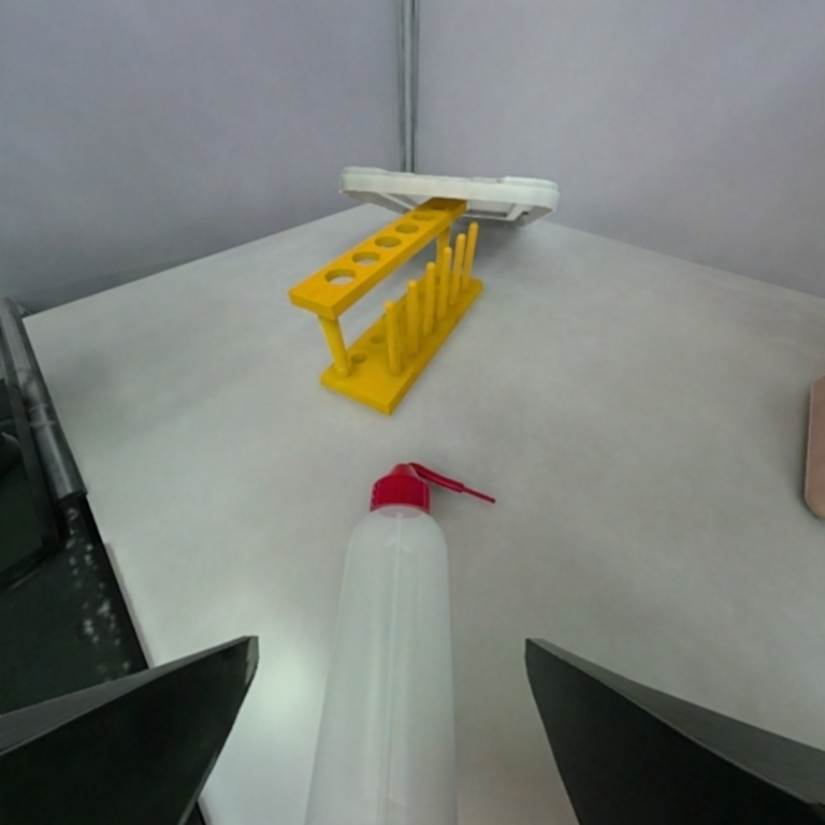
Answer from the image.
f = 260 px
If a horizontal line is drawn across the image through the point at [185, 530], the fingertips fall below it.
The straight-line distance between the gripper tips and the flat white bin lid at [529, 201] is 0.310 m.
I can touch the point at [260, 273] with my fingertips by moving 0.210 m to the left, 0.201 m up and 0.341 m forward.
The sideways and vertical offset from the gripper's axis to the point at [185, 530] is 0.145 m to the left and 0.029 m down.
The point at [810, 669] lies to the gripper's right.
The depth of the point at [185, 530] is 0.175 m.
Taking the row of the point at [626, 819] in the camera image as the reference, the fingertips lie above it.
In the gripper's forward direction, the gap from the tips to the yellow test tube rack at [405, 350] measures 0.200 m.
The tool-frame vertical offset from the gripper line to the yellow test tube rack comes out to 0.090 m up.
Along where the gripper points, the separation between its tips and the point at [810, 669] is 0.040 m.
